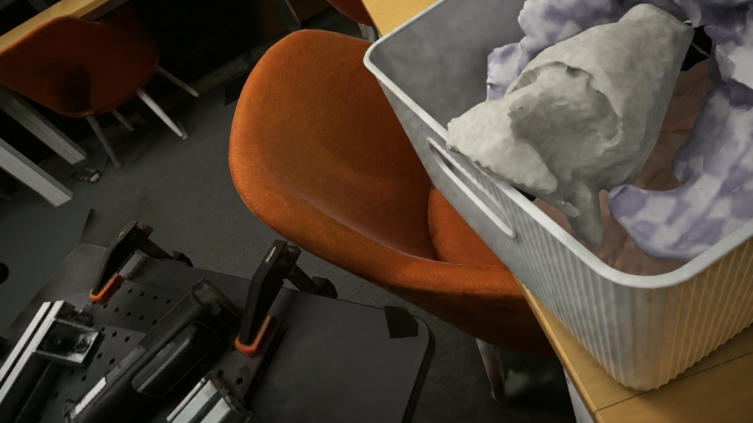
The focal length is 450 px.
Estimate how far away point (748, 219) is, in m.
0.219
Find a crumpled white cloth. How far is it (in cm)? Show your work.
Pixel: (566, 147)
Opposite edges: (521, 189), (647, 3)
Apparent size = sqrt((647 - 521)^2 + (189 - 3)^2) = 225 px
Actual size ≈ 10.9 cm
Depth = focal length * actual size / apparent size = 450 * 10.9 / 225 = 21.8 cm
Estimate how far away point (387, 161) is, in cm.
85.0
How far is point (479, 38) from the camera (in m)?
0.408
